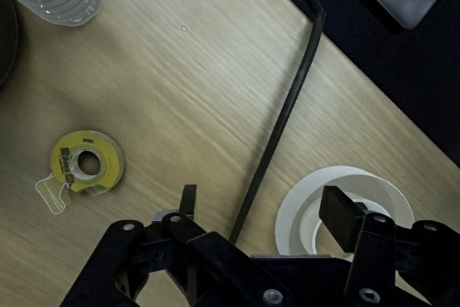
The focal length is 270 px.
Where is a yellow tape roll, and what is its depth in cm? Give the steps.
Pixel: (53, 197)
Edge pixels: (35, 186), (119, 148)
Span in pixels = sqrt((119 - 35)**2 + (186 - 148)**2) = 92 px
Real span ~ 7.6 cm
Distance = focal length * real span / span in pixels = 270 * 7.6 / 92 = 22.3 cm
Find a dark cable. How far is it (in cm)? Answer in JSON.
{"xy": [311, 2], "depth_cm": 24.1}
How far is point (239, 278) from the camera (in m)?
0.079
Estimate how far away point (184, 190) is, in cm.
14.9
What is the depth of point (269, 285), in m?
0.076
